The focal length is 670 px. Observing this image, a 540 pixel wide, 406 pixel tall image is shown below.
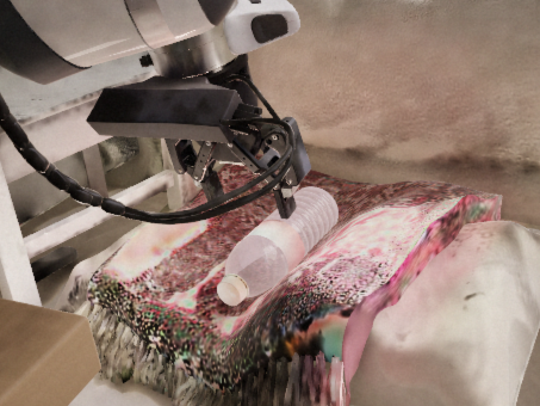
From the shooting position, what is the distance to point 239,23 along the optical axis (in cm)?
54.8

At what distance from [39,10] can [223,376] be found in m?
0.37

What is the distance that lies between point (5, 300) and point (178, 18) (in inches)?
9.42

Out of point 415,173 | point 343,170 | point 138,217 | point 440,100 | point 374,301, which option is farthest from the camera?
point 343,170

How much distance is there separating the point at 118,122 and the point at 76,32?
11.2 centimetres

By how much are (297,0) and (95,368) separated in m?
0.73

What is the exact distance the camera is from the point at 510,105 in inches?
29.67

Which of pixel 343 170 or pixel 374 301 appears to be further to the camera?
pixel 343 170

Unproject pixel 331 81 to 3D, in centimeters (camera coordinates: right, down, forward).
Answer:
(8.1, -15.7, 87.0)

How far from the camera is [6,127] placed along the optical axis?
327 millimetres

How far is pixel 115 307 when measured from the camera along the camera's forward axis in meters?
0.71

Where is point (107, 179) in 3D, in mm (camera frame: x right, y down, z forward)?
(-297, -43, 1223)

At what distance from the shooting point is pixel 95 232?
3.343 feet

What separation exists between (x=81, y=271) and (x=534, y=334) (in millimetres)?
491

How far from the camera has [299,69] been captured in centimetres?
90.0

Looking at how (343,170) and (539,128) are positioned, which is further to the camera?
(343,170)

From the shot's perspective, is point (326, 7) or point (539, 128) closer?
point (539, 128)

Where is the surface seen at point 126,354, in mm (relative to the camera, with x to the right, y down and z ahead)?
(-149, 157, 696)

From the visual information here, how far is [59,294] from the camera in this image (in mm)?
899

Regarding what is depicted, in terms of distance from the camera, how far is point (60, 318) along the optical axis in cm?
25.2

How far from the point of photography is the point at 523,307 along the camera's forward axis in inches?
23.38

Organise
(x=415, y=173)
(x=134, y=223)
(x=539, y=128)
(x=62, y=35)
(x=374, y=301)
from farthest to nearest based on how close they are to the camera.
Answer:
(x=134, y=223), (x=415, y=173), (x=539, y=128), (x=374, y=301), (x=62, y=35)

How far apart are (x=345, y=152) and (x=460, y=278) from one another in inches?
14.94
